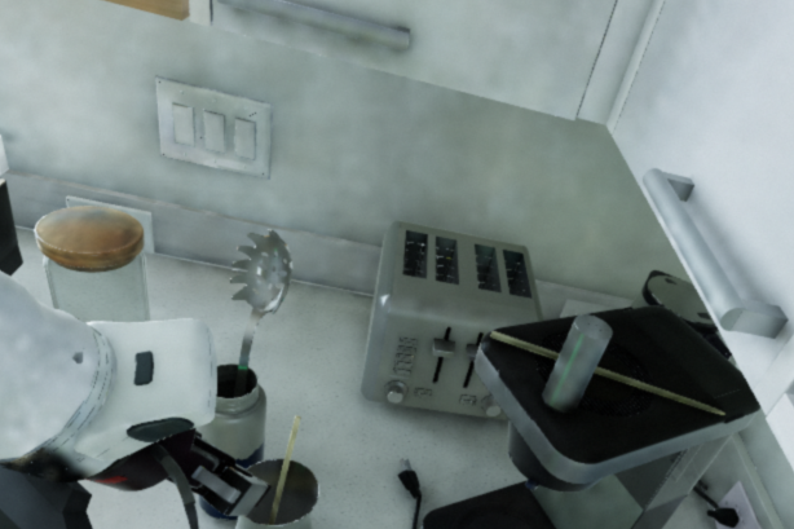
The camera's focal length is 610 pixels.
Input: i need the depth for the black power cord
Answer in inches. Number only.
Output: 32.6
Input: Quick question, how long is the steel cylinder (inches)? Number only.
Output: 3.4
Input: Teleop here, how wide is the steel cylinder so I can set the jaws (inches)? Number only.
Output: 1.2
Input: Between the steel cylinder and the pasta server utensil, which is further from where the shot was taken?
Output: pasta server utensil
